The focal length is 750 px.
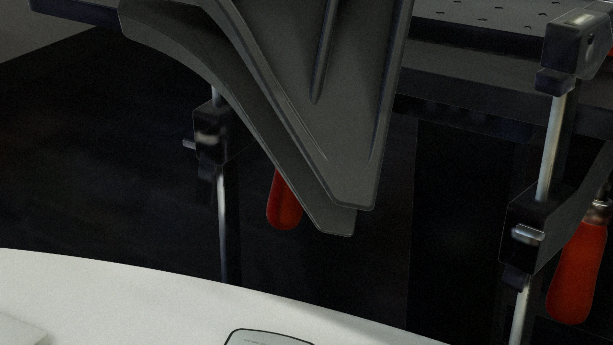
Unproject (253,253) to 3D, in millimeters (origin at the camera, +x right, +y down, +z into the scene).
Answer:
(-126, 190, 1765)

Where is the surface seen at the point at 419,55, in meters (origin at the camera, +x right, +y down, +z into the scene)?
(0.061, -0.062, 0.402)

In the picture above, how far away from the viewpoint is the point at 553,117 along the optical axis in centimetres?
33.5

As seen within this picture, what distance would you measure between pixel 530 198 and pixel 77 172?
1.900 meters

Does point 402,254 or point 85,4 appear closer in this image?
point 85,4

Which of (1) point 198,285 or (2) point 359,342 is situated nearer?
(2) point 359,342

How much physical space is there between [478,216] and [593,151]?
0.496 ft

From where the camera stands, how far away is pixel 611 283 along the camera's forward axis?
1.357 metres

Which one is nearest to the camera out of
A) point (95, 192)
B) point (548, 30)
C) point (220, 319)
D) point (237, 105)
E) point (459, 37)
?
point (237, 105)

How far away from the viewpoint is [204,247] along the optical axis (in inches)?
70.25

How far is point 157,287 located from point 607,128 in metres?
0.276

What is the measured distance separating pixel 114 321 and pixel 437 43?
0.802ft

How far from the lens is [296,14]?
0.236 meters

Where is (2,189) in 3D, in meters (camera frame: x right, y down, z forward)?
(-0.821, 0.047, 2.023)

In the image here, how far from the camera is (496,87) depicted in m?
0.364

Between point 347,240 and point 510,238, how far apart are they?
4.765 feet

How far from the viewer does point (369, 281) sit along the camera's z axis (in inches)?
65.71

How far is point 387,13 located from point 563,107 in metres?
0.128

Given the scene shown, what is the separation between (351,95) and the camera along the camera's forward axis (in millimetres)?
231

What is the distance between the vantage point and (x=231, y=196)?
1.592 feet

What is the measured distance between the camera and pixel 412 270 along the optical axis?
56.9cm

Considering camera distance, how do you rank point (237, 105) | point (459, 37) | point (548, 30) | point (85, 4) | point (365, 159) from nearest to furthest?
point (365, 159), point (237, 105), point (548, 30), point (459, 37), point (85, 4)
